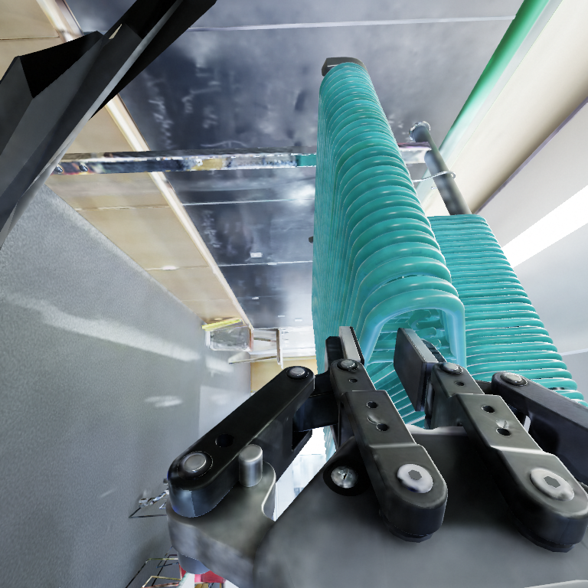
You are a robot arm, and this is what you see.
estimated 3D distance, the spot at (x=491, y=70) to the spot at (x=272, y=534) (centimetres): 180.2
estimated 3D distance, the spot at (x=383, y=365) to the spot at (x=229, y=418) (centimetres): 37.7
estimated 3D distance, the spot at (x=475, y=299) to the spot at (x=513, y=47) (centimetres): 146.8
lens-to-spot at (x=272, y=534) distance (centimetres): 6.3
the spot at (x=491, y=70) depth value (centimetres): 136.0
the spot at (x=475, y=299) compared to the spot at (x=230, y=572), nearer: spot at (x=230, y=572)
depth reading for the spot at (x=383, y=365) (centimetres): 43.8
